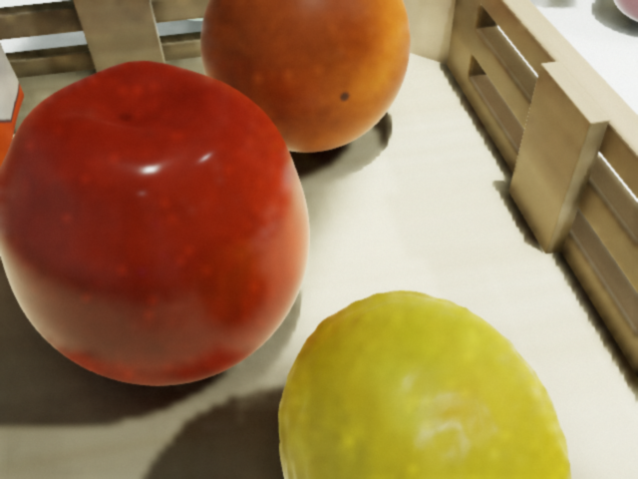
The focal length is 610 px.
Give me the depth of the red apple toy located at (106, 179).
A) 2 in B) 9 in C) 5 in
C

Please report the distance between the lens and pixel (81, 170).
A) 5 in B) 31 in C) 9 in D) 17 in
A

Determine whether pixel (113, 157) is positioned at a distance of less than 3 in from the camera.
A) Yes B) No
B

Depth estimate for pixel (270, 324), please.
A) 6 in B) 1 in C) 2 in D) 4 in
A

